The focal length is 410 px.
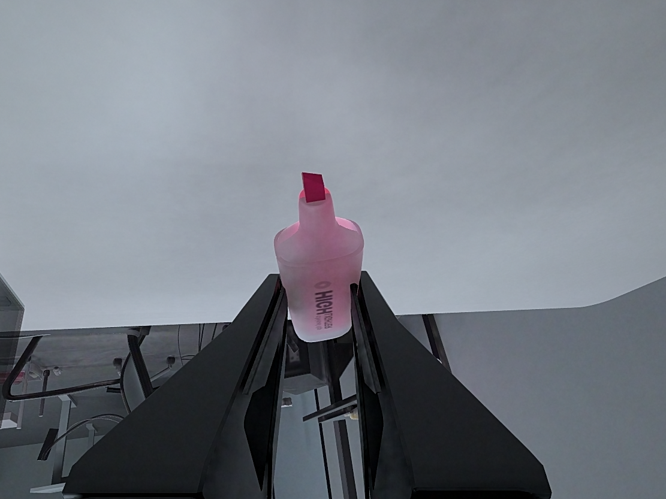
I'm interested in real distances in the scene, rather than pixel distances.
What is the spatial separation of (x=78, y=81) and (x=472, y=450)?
18.6 centimetres

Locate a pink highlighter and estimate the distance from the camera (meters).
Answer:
[332, 256], 0.104 meters

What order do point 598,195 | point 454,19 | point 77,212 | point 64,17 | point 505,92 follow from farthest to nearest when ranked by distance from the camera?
1. point 598,195
2. point 77,212
3. point 505,92
4. point 454,19
5. point 64,17

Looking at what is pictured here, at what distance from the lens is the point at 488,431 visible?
69mm

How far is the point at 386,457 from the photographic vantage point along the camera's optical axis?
8.2 cm

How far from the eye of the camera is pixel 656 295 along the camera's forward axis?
0.955 meters

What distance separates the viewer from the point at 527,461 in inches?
2.48

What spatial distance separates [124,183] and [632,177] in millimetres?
347

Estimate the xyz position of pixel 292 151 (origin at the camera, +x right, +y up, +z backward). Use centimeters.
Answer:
(-2.2, 5.3, -22.0)

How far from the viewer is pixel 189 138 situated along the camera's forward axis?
7.84 inches

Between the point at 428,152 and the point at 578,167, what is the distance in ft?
0.395

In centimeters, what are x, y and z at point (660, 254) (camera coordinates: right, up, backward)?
(38.3, -0.5, -48.1)

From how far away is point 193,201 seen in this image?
245mm

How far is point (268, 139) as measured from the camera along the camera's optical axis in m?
0.209

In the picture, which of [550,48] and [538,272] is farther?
[538,272]

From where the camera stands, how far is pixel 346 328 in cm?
16.5

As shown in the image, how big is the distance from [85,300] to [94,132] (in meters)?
0.205

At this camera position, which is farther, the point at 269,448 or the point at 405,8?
the point at 405,8
